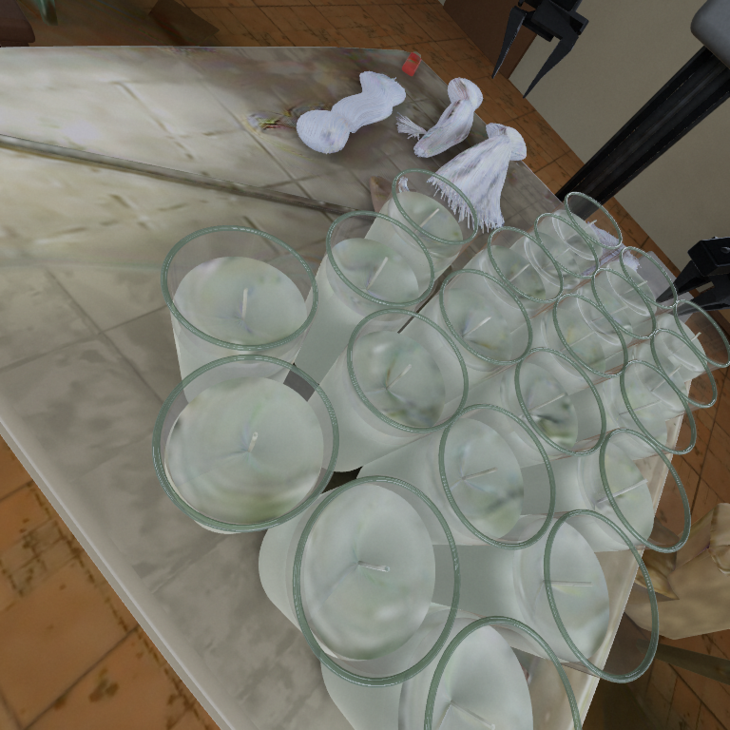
Q: is the camera less than 0.41 meters away from the spot at <226, 399>
A: Yes B: No
A: A: Yes
Q: Tell me whether the spot at <477, 452> is closer to the camera than the white candle at <371, 590>.
A: Yes B: No
A: B: No
Q: In this image, is the spot at <374, 285> over 0.1 meters away from the camera?
A: No B: Yes
A: B: Yes
